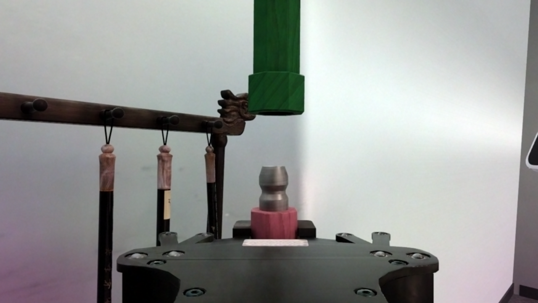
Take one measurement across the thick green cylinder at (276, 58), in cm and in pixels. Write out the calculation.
Actual size ≈ 2.0 cm
Opposite edges: (253, 58), (299, 58)
Apparent size = 299 − 253 = 46 px
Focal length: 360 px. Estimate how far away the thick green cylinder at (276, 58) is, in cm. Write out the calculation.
Depth = focal length × actual size ÷ apparent size = 360 × 2.0 ÷ 46 = 15.7 cm
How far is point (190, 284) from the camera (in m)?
0.080
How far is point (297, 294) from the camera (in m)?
0.075
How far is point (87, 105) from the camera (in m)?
0.215
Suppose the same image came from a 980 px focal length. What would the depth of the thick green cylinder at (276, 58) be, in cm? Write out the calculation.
Depth = focal length × actual size ÷ apparent size = 980 × 2.0 ÷ 46 = 42.6 cm
